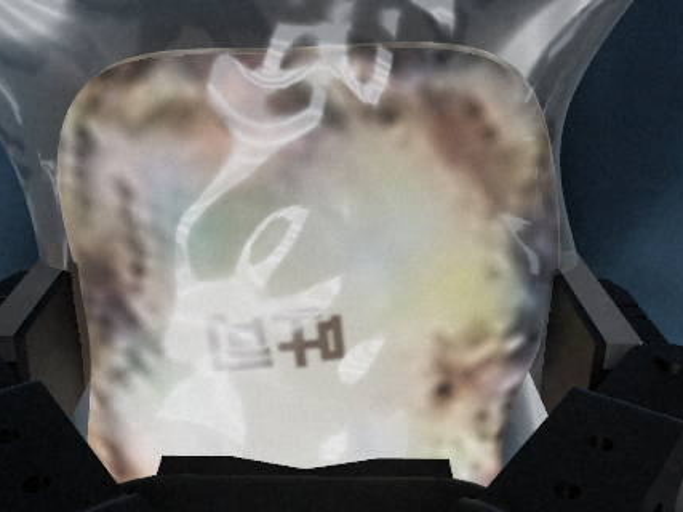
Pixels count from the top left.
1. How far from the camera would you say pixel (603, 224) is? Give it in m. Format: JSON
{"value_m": 0.162}
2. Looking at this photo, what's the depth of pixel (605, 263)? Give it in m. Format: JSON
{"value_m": 0.165}
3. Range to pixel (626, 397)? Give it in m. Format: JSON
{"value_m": 0.100}
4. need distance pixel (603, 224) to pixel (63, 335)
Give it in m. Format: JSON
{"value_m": 0.100}
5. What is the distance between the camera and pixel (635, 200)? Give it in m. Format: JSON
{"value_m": 0.160}
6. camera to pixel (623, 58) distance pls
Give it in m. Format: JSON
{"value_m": 0.150}
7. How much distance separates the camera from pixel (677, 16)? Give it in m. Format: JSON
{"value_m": 0.147}
